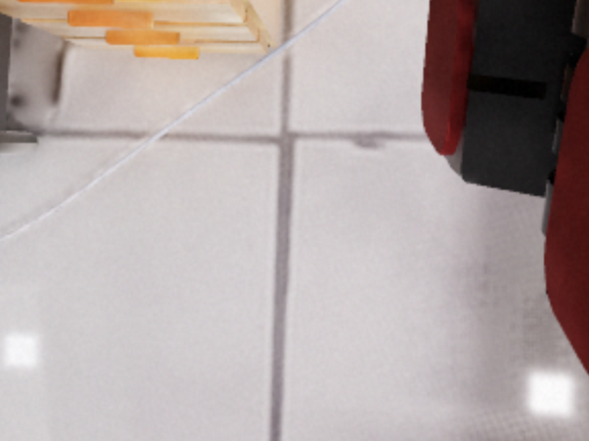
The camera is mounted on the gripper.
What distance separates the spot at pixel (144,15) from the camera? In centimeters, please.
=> 32.0 cm
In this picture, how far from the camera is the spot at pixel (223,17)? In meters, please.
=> 0.328 m
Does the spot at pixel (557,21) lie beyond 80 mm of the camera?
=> yep
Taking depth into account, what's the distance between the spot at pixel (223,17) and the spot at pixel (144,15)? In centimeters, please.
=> 3.6 cm
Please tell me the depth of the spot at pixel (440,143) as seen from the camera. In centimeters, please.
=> 14.7 cm
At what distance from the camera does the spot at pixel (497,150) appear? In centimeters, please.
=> 13.7 cm
